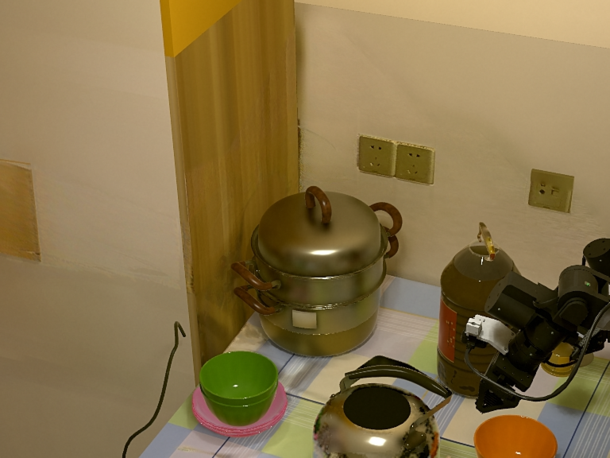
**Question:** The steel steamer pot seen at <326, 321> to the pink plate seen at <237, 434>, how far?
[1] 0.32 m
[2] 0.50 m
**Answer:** [1]

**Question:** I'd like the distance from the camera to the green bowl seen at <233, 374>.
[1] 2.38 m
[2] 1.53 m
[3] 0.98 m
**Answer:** [1]

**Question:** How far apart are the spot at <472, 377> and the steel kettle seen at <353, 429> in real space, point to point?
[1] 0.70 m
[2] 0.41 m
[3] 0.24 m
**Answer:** [2]

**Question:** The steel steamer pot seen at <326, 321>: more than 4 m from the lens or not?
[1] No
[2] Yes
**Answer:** [1]

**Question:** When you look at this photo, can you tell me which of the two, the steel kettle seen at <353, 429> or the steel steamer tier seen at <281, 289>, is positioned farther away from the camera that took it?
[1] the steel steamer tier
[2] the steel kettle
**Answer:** [1]

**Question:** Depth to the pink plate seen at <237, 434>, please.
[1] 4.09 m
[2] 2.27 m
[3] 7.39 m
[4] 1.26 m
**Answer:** [2]

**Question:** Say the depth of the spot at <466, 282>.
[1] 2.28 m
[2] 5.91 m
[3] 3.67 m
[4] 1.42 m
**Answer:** [1]

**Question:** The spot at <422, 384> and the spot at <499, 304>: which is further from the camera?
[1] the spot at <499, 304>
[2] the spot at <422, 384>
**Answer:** [2]

